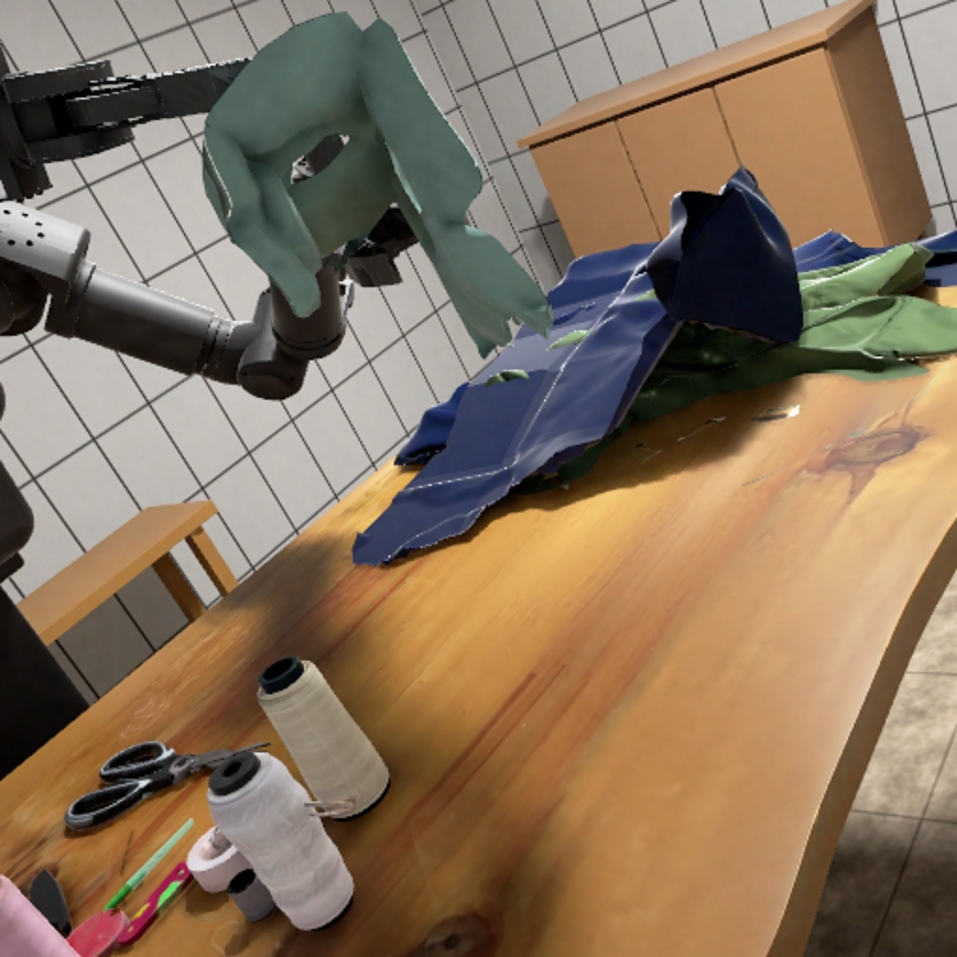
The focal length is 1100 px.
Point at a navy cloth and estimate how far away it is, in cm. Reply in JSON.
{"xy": [516, 438], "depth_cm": 130.3}
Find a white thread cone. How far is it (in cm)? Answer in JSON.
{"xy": [243, 802], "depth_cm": 68.6}
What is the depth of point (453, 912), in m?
0.701
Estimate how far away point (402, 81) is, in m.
0.645
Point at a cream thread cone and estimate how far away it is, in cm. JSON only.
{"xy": [342, 757], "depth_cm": 81.4}
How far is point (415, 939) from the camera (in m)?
0.694
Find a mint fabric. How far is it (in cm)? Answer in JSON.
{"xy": [363, 181], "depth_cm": 76.7}
